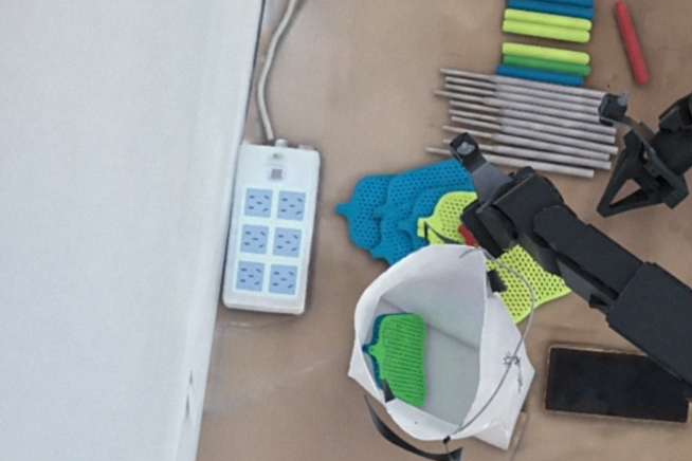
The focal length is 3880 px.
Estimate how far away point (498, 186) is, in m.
4.376
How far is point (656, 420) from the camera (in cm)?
449.2
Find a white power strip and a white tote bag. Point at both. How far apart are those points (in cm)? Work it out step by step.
White power strip: pixel (277, 258), depth ≈ 449.9 cm
White tote bag: pixel (499, 375), depth ≈ 427.8 cm
Gap in the image plane ≈ 29.4 cm
Depth gap = 449.9 − 427.8 = 22.1 cm
Total distance = √(gap in the image plane² + depth gap²) = √(29.4² + 22.1²) = 36.8 cm
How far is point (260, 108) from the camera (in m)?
4.547
